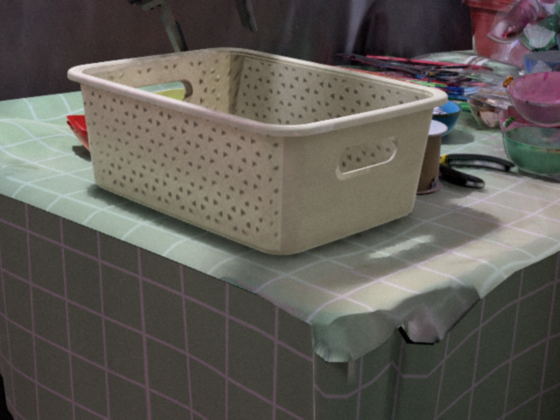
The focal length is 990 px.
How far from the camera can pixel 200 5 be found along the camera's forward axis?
1203 mm

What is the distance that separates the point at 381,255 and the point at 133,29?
1.764 ft

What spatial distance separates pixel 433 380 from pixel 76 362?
339mm

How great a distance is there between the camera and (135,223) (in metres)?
0.784

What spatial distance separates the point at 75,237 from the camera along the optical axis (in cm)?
81.9

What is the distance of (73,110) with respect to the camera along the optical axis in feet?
3.563

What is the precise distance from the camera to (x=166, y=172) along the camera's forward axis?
0.782 meters

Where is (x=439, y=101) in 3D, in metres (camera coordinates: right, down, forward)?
(0.126, -0.086, 0.778)

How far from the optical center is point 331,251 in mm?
739

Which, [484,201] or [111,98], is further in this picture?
[484,201]

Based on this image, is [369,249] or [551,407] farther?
[551,407]

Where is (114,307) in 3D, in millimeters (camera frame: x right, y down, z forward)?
(-135, 79, 807)

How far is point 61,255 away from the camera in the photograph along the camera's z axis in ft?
2.753

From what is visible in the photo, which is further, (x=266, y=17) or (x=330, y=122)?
(x=266, y=17)

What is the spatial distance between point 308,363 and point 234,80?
0.389 meters

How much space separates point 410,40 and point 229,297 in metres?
0.861

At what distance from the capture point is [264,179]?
70.2 cm
